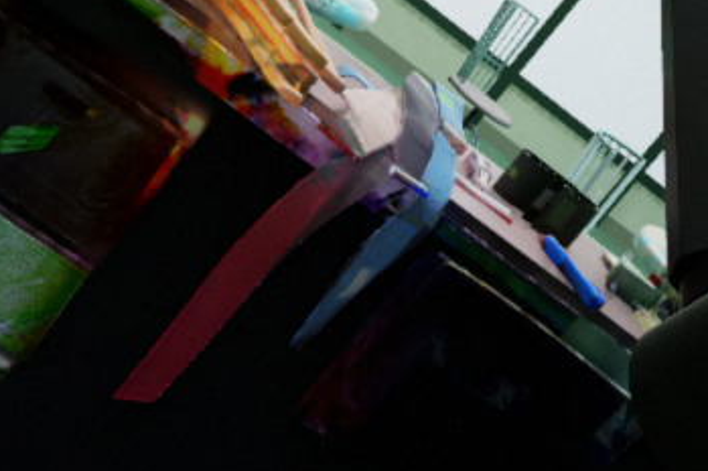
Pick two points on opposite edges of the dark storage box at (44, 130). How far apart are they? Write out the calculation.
True span ~ 15.1 cm
Endpoints: (2, 192), (87, 69)
Span in the image = sqrt((87 - 2)**2 + (192 - 69)**2) = 150 px
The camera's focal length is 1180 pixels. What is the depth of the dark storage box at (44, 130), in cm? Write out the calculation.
Distance = focal length * true span / span in the image = 1180 * 15.1 / 150 = 118.8 cm
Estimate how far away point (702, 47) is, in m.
0.912
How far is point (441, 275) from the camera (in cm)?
115.1
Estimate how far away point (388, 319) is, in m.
1.171
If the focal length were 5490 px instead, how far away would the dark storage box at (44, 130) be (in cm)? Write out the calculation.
Distance = focal length * true span / span in the image = 5490 * 15.1 / 150 = 552.7 cm
